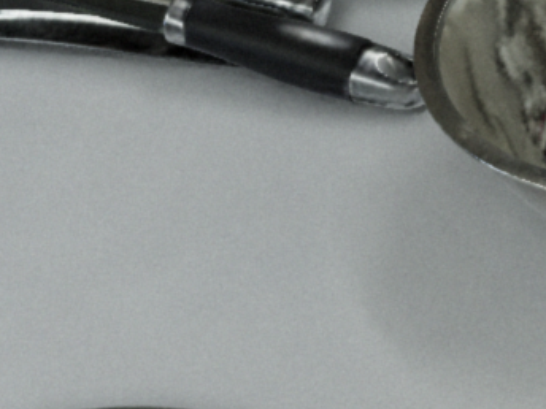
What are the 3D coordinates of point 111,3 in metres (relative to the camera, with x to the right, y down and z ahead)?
(-0.075, -0.094, 1.716)

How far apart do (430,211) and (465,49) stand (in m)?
0.074

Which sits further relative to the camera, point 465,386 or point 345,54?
point 345,54

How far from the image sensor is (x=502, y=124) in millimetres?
1632

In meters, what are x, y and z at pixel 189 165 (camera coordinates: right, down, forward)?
(-0.038, -0.018, 1.670)

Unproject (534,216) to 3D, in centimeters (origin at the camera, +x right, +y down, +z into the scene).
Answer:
(11.5, 0.5, 161.6)

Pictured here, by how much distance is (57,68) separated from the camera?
68.14 inches

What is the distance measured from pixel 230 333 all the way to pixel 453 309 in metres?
0.097

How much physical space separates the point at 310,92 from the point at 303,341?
16.0 centimetres

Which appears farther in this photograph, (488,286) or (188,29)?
(188,29)

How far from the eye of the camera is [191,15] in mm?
1698

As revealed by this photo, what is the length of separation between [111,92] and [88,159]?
4.5 cm

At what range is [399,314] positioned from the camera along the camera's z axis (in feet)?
5.196

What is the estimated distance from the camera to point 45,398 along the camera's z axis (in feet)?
5.170

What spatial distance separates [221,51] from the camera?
5.557ft

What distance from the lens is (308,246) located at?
5.320 feet

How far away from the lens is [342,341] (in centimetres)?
157.7

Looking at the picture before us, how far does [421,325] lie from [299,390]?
6.2 cm

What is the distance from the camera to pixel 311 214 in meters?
1.636

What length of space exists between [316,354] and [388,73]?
16.4 centimetres
